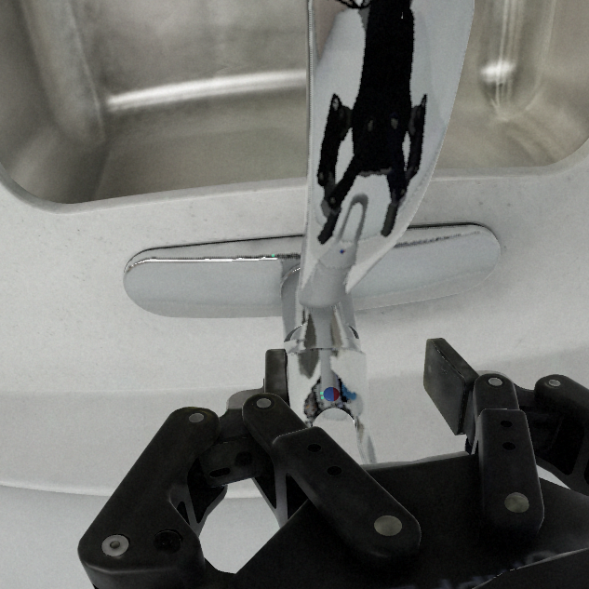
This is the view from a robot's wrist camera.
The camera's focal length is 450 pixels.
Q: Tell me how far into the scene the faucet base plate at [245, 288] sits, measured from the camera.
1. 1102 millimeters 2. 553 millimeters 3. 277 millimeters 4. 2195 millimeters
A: 3.
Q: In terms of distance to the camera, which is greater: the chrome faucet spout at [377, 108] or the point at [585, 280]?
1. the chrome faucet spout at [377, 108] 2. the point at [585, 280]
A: 2.
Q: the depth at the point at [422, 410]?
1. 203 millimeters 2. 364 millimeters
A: 2.
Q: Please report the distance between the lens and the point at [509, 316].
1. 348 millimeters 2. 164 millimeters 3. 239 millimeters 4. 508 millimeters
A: 1.
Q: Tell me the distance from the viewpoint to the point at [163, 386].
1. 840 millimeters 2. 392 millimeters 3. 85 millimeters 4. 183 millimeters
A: 2.
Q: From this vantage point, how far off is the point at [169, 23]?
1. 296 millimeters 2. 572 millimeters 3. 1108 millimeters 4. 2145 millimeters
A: 1.
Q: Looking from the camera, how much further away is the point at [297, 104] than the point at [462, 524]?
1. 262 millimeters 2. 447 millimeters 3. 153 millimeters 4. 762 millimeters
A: 1.
